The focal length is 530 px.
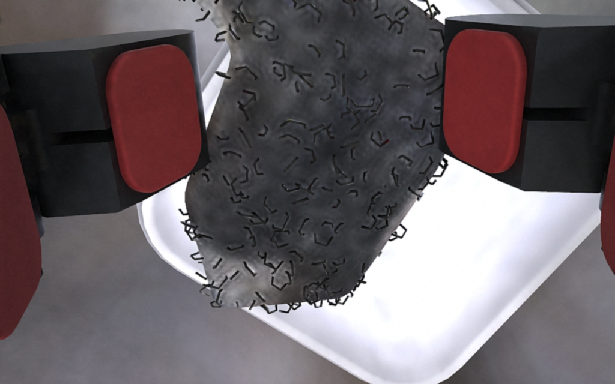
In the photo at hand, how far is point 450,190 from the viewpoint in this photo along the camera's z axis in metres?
0.334

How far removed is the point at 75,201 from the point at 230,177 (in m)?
0.047

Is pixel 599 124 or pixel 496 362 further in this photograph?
pixel 496 362

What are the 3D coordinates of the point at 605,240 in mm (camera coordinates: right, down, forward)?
(51, 8, 91)

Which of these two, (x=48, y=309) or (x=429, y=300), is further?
(x=429, y=300)

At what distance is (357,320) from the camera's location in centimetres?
28.1

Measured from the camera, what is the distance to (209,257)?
0.563 feet

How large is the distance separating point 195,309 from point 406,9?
0.192 meters

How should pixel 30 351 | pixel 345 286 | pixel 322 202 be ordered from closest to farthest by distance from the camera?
pixel 322 202 → pixel 345 286 → pixel 30 351

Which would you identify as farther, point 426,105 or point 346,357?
point 346,357

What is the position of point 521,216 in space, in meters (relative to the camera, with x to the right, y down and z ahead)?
(0.107, 0.012, 0.263)

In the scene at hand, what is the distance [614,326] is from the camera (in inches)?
9.53

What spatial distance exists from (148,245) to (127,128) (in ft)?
0.612

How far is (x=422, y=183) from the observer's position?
0.549 ft

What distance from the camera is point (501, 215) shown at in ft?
0.906

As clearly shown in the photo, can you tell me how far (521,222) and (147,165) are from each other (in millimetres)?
197

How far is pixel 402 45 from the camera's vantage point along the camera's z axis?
14.9cm

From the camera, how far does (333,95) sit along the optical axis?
147mm

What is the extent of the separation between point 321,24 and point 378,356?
0.179m

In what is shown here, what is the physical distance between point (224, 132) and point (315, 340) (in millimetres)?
127

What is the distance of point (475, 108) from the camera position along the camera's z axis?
134mm

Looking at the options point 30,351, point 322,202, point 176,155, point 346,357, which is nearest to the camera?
point 176,155

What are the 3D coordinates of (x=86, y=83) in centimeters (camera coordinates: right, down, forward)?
(-4.8, -2.4, 11.3)
